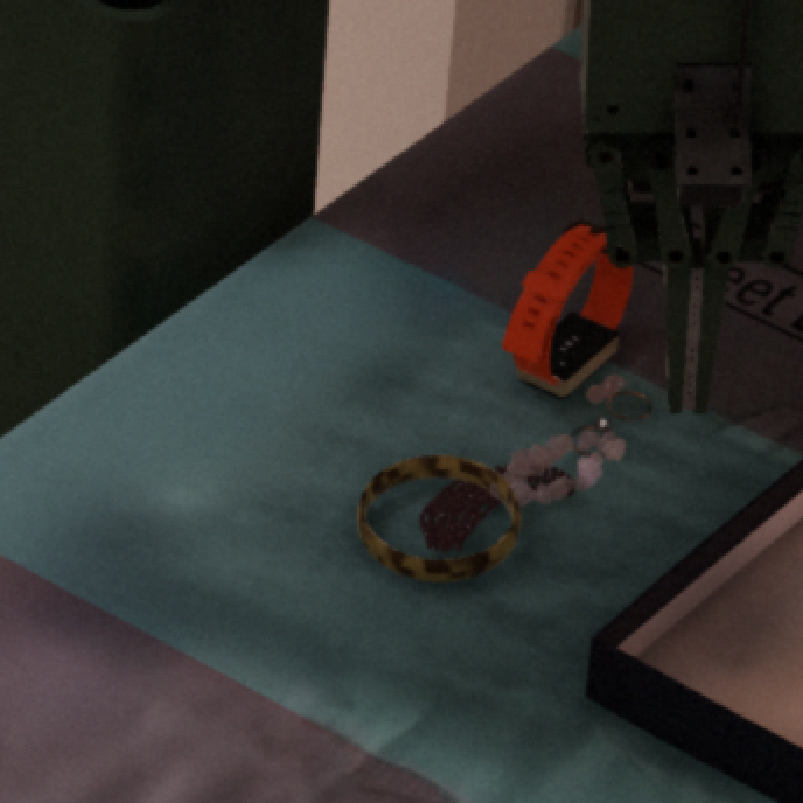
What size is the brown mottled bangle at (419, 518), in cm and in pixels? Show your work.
True size ≈ 6.3 cm
Opposite edges: (357, 518), (519, 518)
Apparent size = 519 - 357 = 162 px
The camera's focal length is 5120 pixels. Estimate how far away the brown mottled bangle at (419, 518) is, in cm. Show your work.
Distance from the camera = focal length * true size / apparent size = 5120 * 6.3 / 162 = 199.1 cm
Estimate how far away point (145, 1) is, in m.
2.072
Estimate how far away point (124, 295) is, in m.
2.147
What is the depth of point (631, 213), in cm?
193.9
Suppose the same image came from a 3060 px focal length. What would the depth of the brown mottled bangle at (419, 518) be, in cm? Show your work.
Distance from the camera = focal length * true size / apparent size = 3060 * 6.3 / 162 = 119.0 cm
